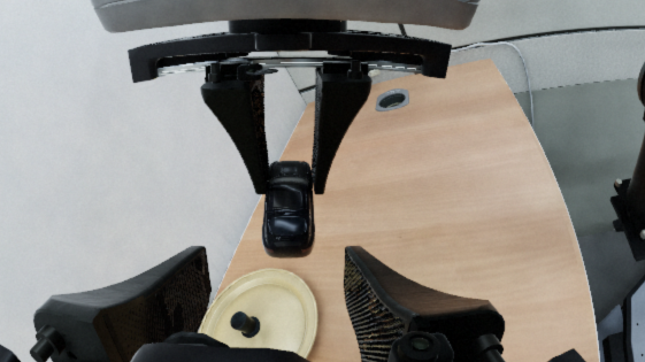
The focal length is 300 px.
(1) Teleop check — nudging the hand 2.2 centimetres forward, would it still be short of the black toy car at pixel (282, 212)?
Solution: yes
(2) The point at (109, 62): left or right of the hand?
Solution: Left, no doubt.
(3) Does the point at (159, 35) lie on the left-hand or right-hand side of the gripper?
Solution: Left, that's it.
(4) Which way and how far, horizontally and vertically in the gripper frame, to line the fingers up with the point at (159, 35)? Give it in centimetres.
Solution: Shift 19.4 centimetres to the left and 18.3 centimetres up.
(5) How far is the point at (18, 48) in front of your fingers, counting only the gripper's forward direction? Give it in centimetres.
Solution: Approx. 11.7 centimetres.
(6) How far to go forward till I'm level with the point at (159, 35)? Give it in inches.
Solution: About 11.9 inches, forward only.
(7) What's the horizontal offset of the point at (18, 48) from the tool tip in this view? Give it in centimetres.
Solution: 28.7 centimetres to the left or so.
